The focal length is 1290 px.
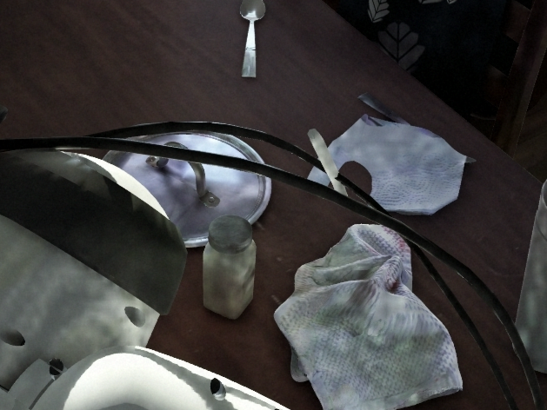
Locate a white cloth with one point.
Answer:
(403, 360)

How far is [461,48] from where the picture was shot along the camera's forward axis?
1.631 m

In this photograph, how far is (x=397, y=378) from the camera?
1.219 meters

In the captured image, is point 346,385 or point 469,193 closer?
point 346,385

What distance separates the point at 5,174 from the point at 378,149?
0.912 meters

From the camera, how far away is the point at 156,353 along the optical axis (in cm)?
52.6

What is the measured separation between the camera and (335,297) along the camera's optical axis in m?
1.241

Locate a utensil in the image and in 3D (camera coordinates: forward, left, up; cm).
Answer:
(250, 8), at (165.8, 2.9, 25.3)

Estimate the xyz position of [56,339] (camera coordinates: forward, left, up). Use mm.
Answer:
(552, 93, -58)

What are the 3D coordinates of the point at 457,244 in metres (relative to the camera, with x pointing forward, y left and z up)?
(1.369, -0.195, -0.042)

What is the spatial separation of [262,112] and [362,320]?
0.366 metres

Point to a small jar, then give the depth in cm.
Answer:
(228, 294), 125.0 cm

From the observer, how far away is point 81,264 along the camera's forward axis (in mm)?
559

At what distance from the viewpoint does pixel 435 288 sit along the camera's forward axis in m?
1.322

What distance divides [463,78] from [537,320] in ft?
1.743

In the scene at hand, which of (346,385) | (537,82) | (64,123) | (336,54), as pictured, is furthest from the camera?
(537,82)

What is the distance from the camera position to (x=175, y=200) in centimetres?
138.3

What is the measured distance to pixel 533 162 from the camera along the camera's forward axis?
261.3 centimetres

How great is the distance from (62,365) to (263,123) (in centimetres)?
96.2

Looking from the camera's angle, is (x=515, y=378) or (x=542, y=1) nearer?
(x=515, y=378)

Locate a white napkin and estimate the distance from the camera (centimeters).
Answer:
(435, 168), 143.7 centimeters
